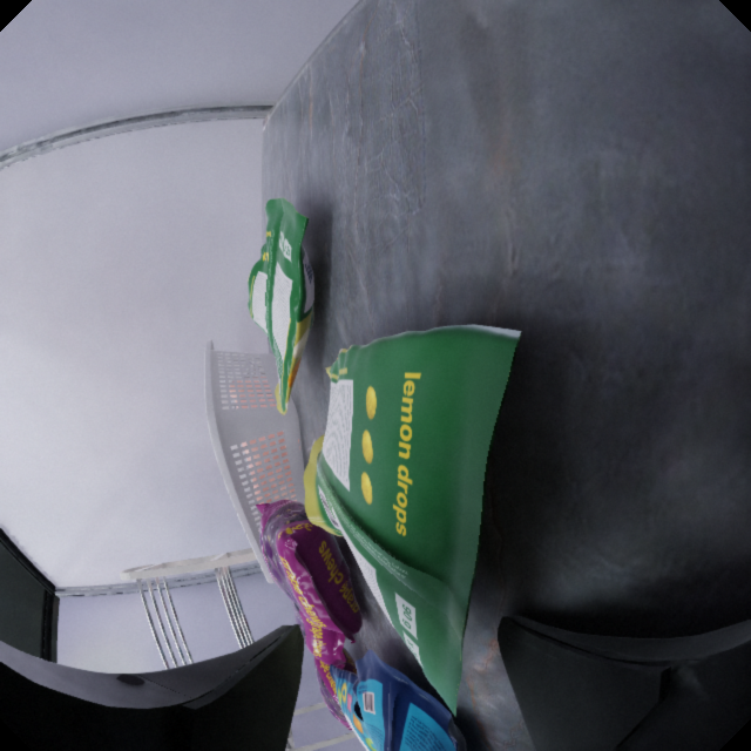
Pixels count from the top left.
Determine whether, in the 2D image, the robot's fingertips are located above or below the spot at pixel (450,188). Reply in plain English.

In the 2D image, the robot's fingertips are below the spot at pixel (450,188).

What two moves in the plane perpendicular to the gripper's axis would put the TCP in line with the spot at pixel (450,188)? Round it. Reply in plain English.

In gripper coordinates, pointing the fingers straight at the spot at pixel (450,188) calls for a shift of 1 cm to the right and 13 cm up.

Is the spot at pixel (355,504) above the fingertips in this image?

Yes.

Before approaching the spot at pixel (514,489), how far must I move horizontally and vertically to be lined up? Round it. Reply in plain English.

Lining the jaws up with the spot at pixel (514,489) requires a translation of 3 cm to the right and 4 cm up.

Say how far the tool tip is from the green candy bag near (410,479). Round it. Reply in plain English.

Measured from the fingertips, the green candy bag near (410,479) is 5 cm away.

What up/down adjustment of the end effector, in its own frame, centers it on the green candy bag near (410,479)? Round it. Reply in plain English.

In the gripper's frame, the vertical correction needed to align with the green candy bag near (410,479) is 5 cm up.

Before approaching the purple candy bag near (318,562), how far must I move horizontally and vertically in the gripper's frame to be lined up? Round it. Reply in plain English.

To center the purple candy bag near (318,562) on the tool axis, the gripper moves 6 cm to the left and 14 cm down.

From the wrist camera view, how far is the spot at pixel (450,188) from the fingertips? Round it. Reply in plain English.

From the end effector fingertips to the spot at pixel (450,188) it is 13 cm.

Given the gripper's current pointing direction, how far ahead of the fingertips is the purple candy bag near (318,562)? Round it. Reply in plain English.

In the pointing direction, the distance still to close between the jaws and the purple candy bag near (318,562) is 16 cm.

